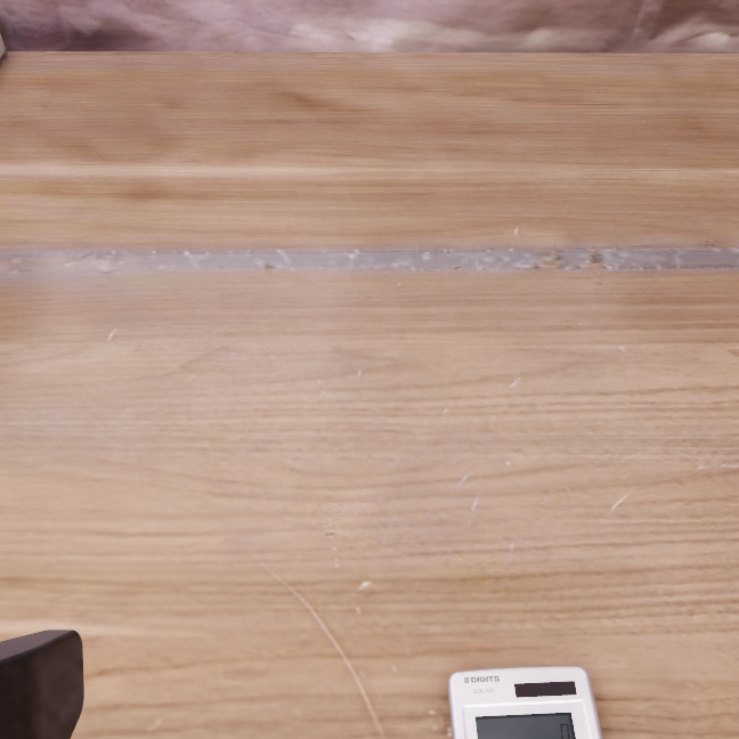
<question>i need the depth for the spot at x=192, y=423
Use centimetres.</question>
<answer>approx. 45.2 centimetres</answer>
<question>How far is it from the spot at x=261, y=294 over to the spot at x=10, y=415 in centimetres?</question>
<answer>approx. 15.2 centimetres</answer>
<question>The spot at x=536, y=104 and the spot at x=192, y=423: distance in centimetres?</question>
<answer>approx. 38.3 centimetres</answer>
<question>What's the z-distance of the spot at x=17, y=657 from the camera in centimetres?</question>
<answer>approx. 9.4 centimetres</answer>
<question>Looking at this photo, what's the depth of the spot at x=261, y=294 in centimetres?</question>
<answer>approx. 52.1 centimetres</answer>
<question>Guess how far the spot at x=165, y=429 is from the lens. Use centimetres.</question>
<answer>approx. 44.9 centimetres</answer>
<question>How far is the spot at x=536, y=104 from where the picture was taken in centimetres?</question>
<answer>approx. 67.0 centimetres</answer>
